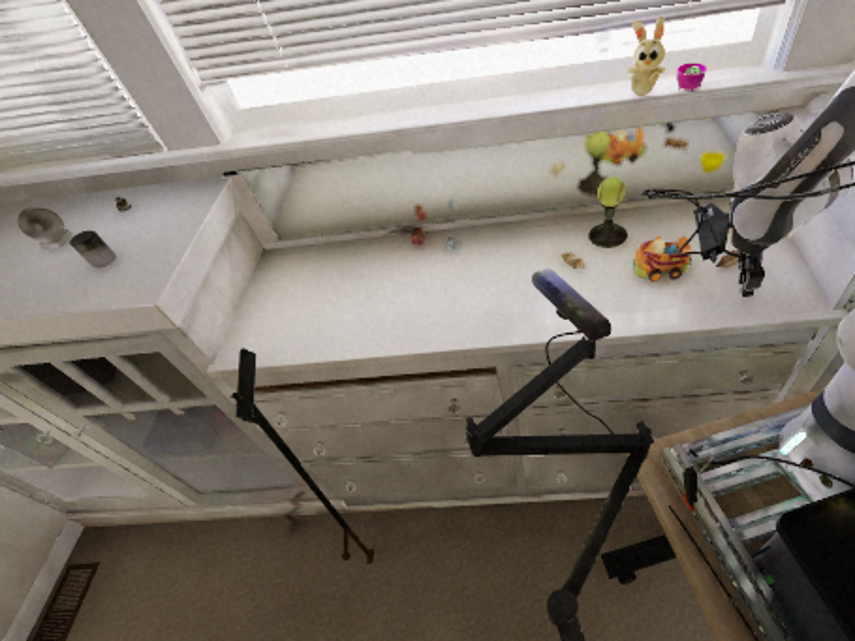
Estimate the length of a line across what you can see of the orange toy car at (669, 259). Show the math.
Actual span ≈ 12.2 cm
Opposite edges: (633, 259), (691, 259)
Span in the image = 691 − 633 = 58 px
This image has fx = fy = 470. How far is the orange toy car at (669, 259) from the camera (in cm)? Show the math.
Depth = focal length × actual span ÷ span in the image = 470 × 12.2 ÷ 58 = 98.9 cm
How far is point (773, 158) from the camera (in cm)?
75.1
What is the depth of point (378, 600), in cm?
157.2
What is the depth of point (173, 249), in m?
1.007
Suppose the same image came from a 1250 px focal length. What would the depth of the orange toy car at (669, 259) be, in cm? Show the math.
Depth = focal length × actual span ÷ span in the image = 1250 × 12.2 ÷ 58 = 262.9 cm
